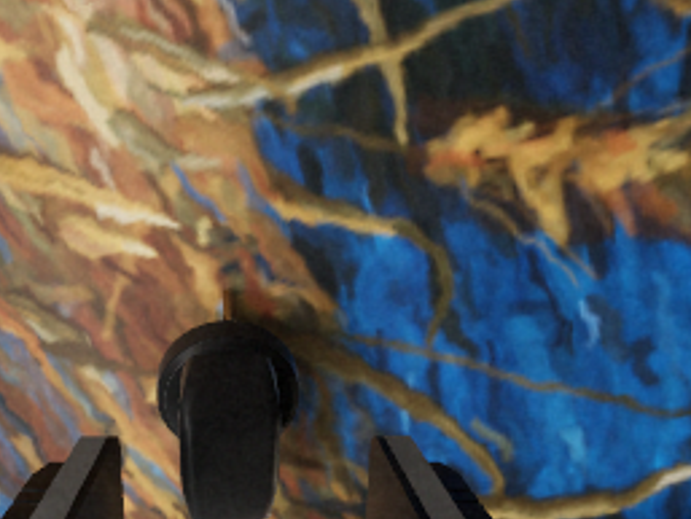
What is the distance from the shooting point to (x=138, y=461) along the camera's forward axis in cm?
17.1

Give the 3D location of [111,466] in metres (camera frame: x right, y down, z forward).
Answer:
(-0.043, 0.038, 0.108)

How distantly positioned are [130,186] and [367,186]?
0.058m

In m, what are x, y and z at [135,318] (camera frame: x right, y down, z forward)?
(-0.058, 0.016, 0.163)

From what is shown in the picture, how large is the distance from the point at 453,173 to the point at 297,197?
0.117ft

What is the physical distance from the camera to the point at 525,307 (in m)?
0.163

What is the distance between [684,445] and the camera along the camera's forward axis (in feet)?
0.553

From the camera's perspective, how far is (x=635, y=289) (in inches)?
6.34

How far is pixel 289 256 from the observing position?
0.160 metres

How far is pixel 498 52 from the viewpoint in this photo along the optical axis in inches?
5.96

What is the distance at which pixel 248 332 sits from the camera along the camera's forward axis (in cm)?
13.7

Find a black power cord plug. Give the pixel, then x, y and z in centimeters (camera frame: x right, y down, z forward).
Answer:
(229, 466), at (-2.5, 4.2, 12.4)

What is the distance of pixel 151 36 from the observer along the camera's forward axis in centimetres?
15.1
